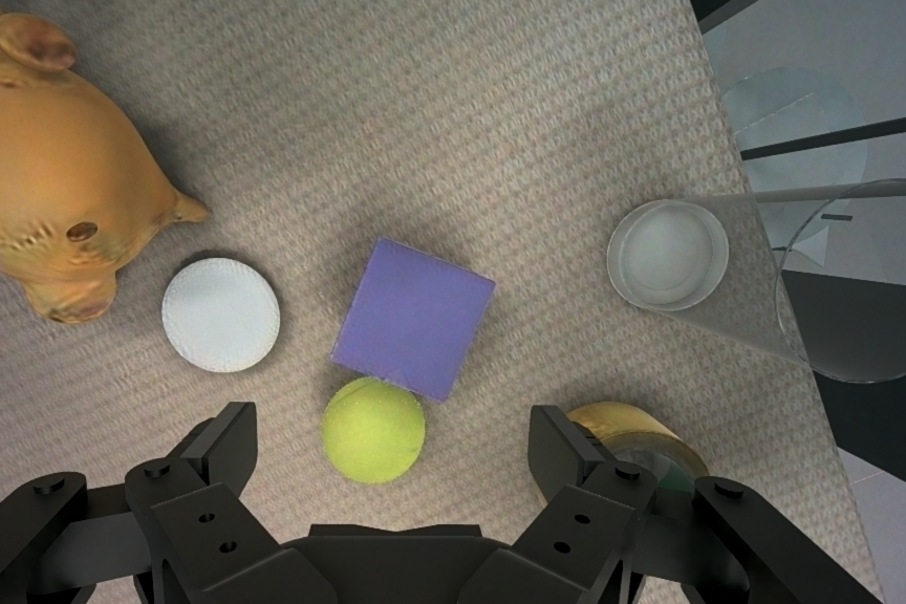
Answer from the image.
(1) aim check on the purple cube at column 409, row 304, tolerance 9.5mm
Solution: No
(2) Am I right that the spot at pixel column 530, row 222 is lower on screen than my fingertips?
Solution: No
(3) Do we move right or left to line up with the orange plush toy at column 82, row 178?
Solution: left
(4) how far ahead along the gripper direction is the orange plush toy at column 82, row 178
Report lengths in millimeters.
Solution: 88
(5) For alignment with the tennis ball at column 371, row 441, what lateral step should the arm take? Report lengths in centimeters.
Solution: left 1.3
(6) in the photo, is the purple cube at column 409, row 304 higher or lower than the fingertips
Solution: Higher
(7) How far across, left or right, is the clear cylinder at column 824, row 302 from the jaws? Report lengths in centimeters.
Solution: right 21.1
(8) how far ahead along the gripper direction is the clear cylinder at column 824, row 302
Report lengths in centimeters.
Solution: 7.7
